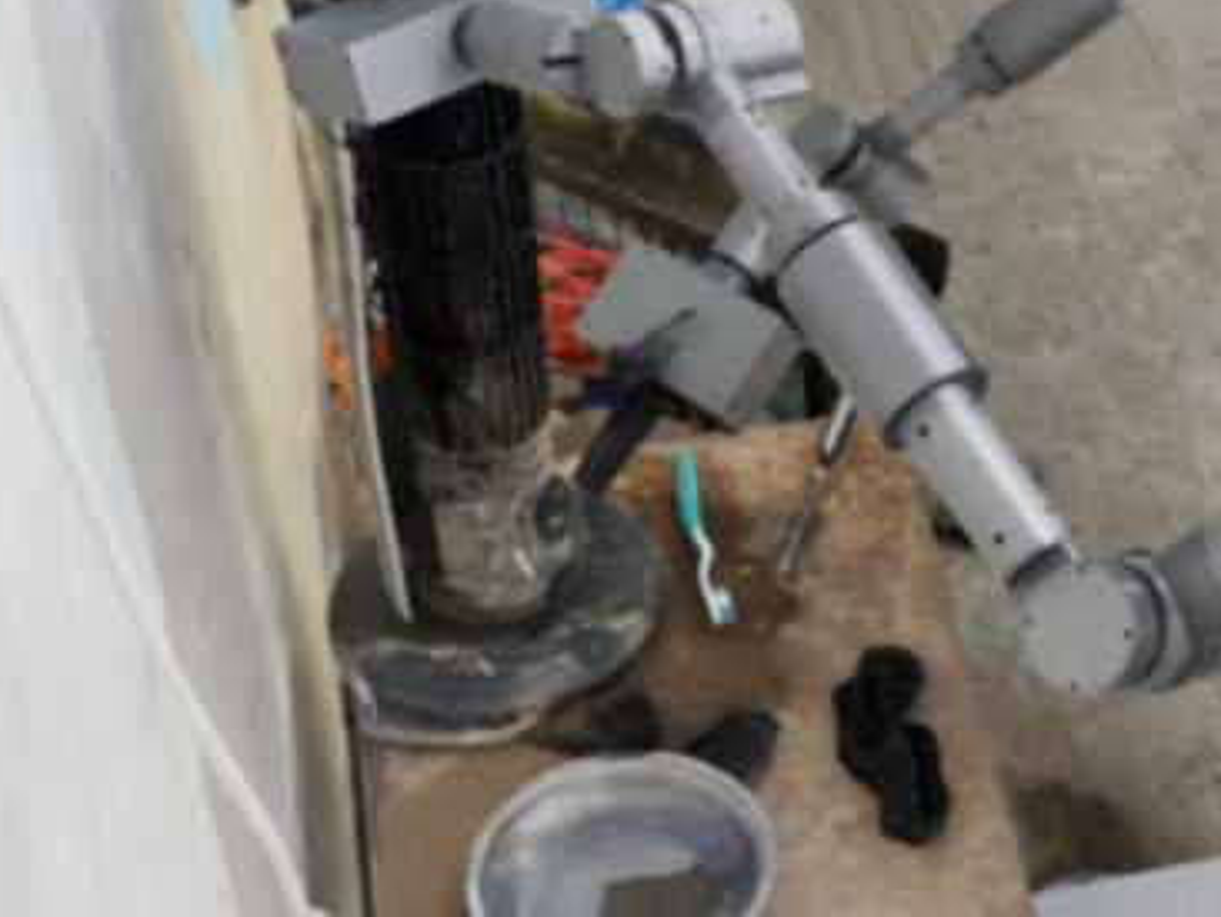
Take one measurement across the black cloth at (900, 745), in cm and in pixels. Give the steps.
Physical size ≈ 6.7 cm
Edge pixels: (837, 759), (937, 738)
Apparent size = √((937 − 837)² + (759 − 738)²) = 102 px
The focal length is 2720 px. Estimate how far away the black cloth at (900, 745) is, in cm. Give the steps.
Depth = focal length × physical size ÷ apparent size = 2720 × 6.7 ÷ 102 = 178.7 cm
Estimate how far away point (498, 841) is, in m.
1.696
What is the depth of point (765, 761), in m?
1.791
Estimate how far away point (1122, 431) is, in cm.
320.2
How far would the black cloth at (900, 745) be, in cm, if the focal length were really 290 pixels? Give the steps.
Depth = focal length × physical size ÷ apparent size = 290 × 6.7 ÷ 102 = 19.0 cm
